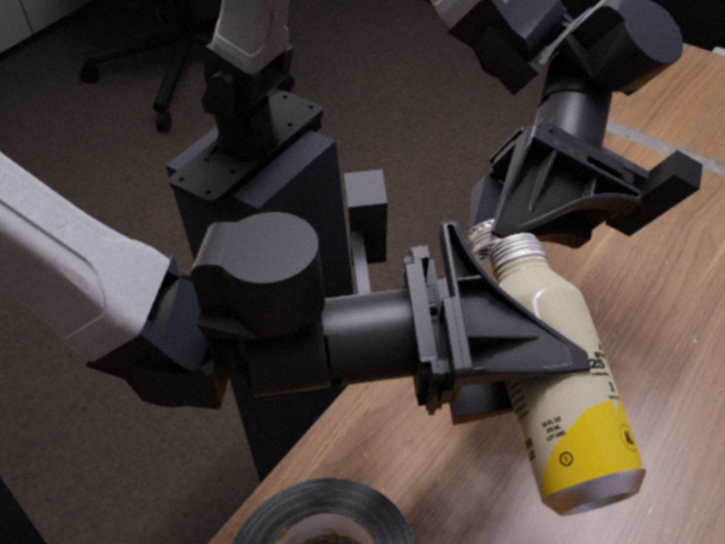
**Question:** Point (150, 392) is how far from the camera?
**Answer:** 568 mm, roughly.

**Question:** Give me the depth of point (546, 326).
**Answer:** About 539 mm from the camera.

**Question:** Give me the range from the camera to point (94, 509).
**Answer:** 1731 mm.

